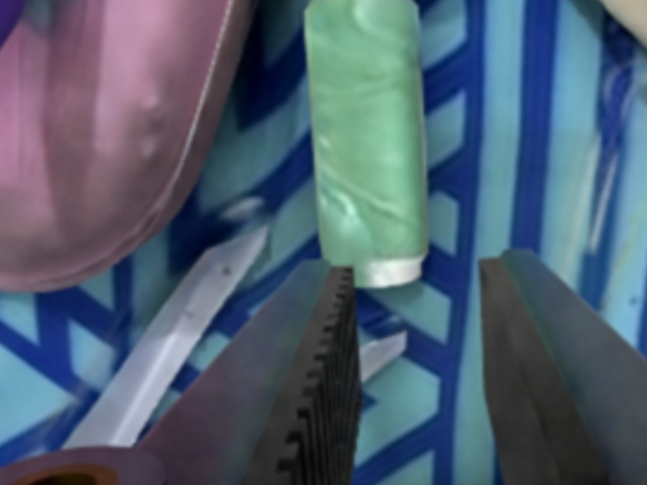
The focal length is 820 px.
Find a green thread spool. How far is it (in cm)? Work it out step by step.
Pixel: (379, 117)
Endpoints: (311, 135), (422, 130)
Span in the image = √((422 − 311)² + (135 − 130)²) = 111 px
True span ≈ 2.1 cm
Distance = focal length × true span ÷ span in the image = 820 × 2.1 ÷ 111 = 15.5 cm
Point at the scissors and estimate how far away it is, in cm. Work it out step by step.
Pixel: (181, 310)
Endpoints: (148, 325), (188, 354)
Span in the image = √((188 − 148)² + (354 − 325)²) = 49 px
True span ≈ 1.0 cm
Distance = focal length × true span ÷ span in the image = 820 × 1.0 ÷ 49 = 16.7 cm
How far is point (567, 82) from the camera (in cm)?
16.4
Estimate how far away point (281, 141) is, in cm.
17.1
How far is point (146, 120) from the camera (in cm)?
12.9
